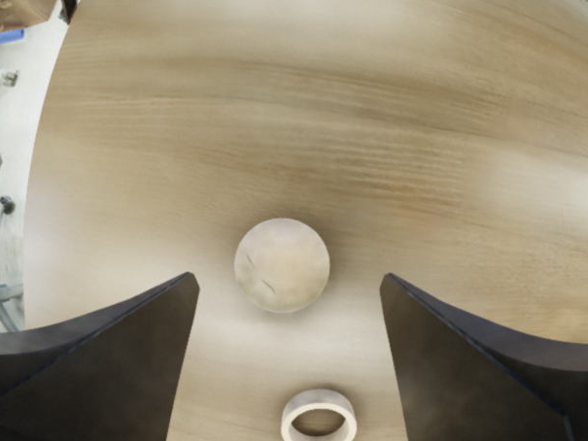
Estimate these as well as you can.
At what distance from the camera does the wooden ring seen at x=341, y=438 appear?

Approx. 0.149 m

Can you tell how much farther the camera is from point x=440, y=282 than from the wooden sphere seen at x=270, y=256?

Approx. 0.039 m

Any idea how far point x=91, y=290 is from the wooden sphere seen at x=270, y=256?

Approx. 0.125 m

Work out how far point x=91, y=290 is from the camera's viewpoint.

Approx. 0.162 m

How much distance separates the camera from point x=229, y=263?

Approx. 0.160 m

